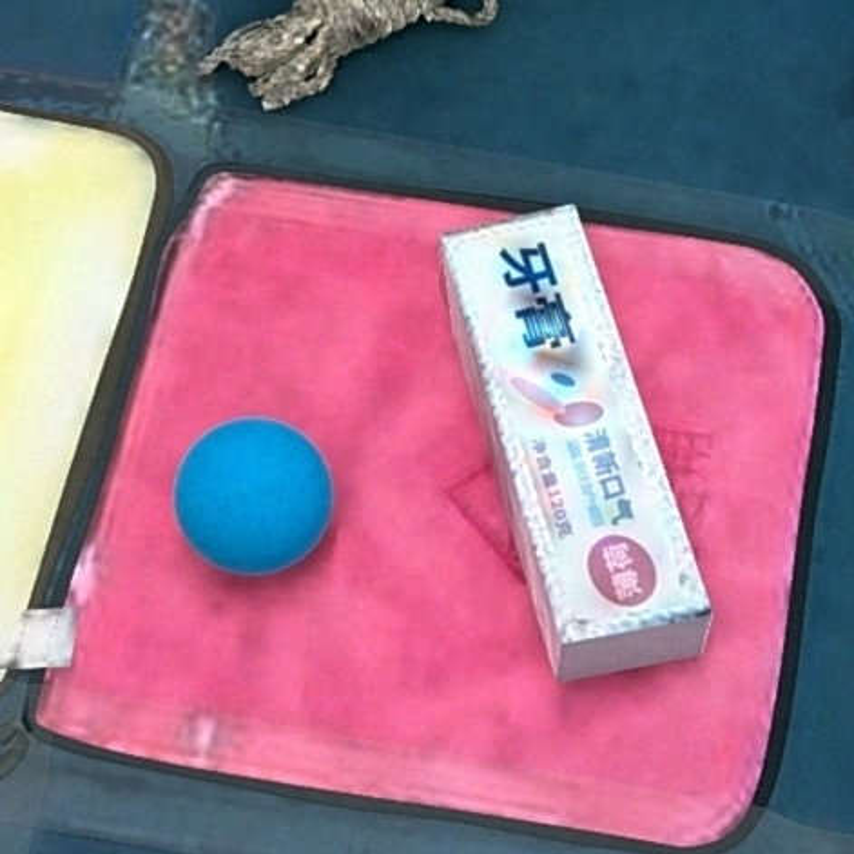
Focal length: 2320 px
| width of the blue ball at (262, 490) | 0.061 m |
